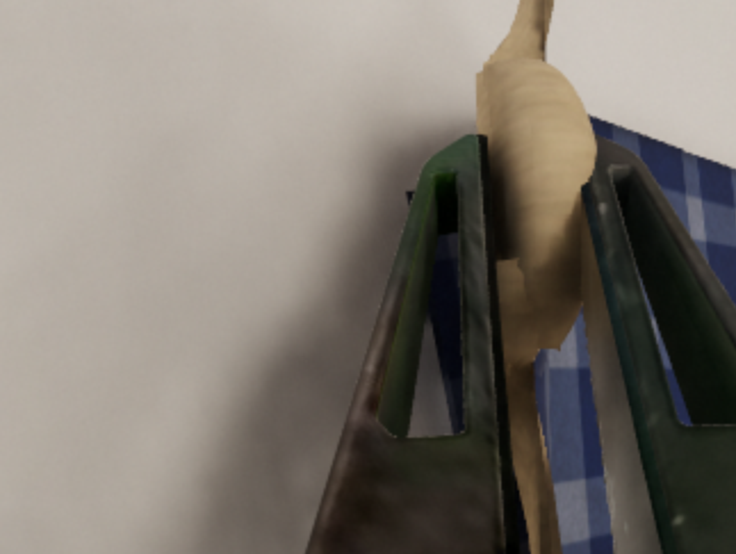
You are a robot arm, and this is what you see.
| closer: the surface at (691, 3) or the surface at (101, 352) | The surface at (101, 352) |
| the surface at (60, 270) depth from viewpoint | 14.3cm |
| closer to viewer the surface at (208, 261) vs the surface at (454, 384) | The surface at (208, 261) |
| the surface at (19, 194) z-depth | 14.0cm |
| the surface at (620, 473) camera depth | 8.7cm |
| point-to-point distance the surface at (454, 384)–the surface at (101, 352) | 7.5cm |
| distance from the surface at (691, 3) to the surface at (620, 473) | 27.1cm |
